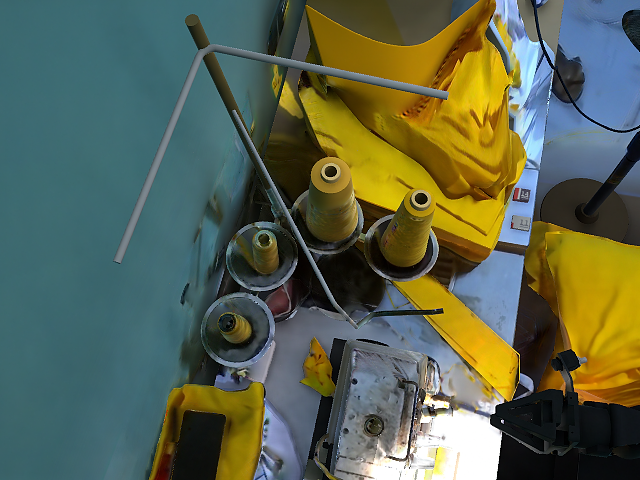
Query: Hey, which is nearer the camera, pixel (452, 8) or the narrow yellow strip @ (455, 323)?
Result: narrow yellow strip @ (455, 323)
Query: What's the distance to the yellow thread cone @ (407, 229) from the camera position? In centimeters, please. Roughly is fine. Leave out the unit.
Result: 87
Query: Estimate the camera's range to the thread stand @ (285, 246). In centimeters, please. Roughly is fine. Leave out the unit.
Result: 105
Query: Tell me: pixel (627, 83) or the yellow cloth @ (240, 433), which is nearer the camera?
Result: yellow cloth @ (240, 433)
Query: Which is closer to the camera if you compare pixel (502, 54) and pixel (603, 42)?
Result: pixel (502, 54)
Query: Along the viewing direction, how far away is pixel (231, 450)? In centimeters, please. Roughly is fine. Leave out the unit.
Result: 97
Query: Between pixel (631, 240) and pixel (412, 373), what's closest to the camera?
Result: pixel (412, 373)
